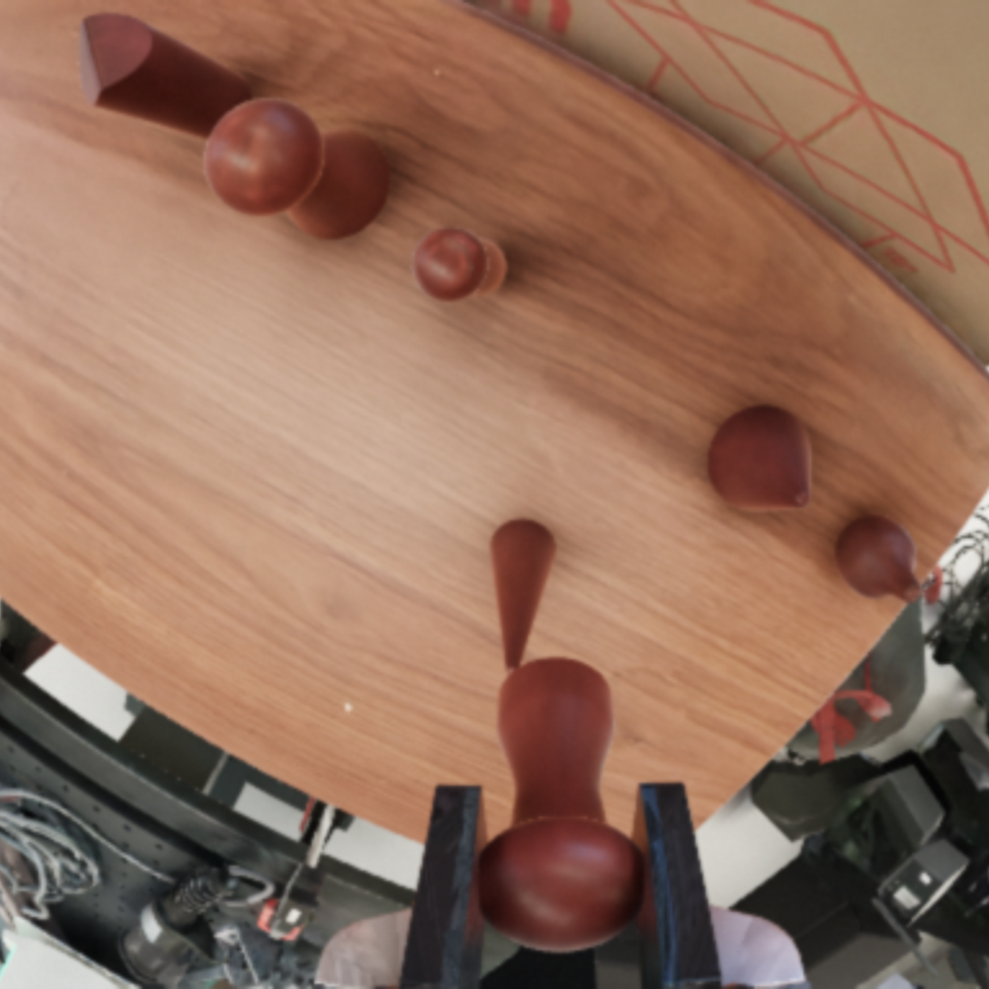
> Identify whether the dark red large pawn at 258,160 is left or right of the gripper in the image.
left
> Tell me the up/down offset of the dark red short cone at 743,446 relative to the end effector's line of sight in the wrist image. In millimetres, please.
up by 28
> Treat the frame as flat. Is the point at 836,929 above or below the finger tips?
below
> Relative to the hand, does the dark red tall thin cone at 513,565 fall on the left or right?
left
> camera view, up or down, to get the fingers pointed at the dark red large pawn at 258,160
up
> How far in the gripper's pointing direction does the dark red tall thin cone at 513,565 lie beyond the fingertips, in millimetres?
108
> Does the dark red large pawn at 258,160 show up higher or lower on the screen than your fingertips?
higher
